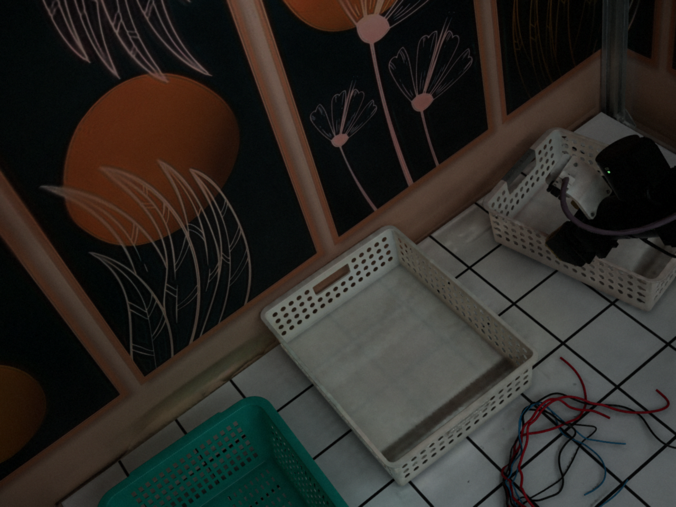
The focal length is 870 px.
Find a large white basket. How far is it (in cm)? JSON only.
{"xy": [435, 377], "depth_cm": 125.4}
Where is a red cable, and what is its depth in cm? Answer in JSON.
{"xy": [520, 474], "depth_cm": 109.6}
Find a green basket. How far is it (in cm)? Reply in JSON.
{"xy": [255, 416], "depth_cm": 118.1}
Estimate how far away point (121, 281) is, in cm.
111.3
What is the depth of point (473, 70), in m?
1.310
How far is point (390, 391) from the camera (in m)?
1.256
